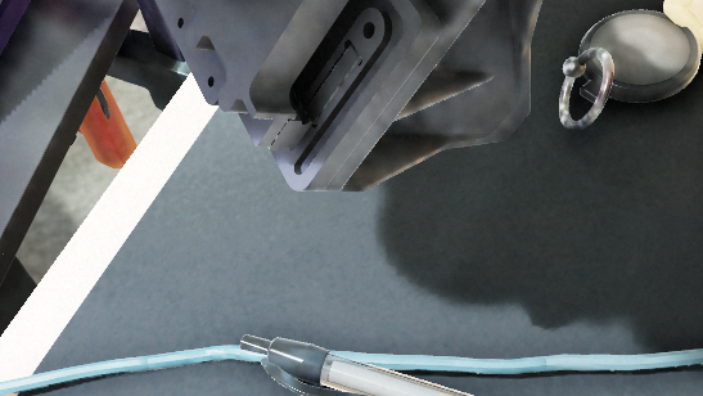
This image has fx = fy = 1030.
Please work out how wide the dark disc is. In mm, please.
46
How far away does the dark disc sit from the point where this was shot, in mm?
339
